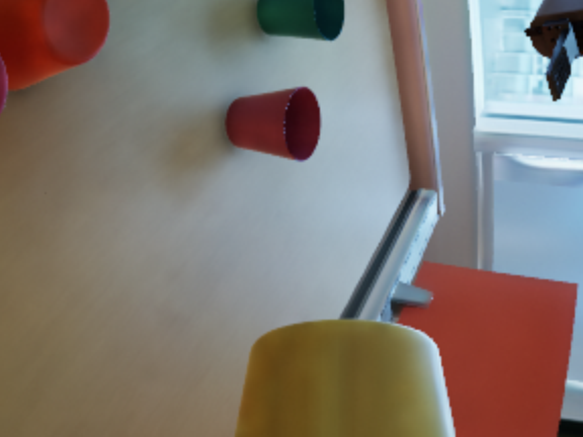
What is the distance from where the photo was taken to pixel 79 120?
372 mm

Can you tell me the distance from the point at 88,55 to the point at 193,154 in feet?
0.715

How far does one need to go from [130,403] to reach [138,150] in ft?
0.760

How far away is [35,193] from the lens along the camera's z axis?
34.6cm

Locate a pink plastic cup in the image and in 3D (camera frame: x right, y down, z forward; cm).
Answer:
[252, 124], at (-4.0, -9.3, 50.2)

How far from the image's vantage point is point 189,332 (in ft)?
1.689

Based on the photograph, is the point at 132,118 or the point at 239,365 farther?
the point at 239,365

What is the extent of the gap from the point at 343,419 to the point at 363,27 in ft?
2.549

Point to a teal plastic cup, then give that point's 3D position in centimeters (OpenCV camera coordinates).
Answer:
(310, 17), at (1.7, -20.7, 50.1)

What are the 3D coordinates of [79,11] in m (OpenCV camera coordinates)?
(-0.127, -0.119, 0.268)

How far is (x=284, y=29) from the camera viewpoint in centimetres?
53.6

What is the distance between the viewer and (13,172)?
12.87 inches

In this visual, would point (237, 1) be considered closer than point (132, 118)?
No

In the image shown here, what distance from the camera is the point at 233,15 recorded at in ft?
1.681

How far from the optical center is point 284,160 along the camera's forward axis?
63.8 centimetres

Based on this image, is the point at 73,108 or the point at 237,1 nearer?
the point at 73,108

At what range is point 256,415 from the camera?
121mm

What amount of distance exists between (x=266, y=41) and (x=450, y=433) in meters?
0.525

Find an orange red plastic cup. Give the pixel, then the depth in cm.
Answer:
[43, 21], 24.8 cm

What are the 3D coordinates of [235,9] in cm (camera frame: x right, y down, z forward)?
(-6.3, -22.1, 51.3)
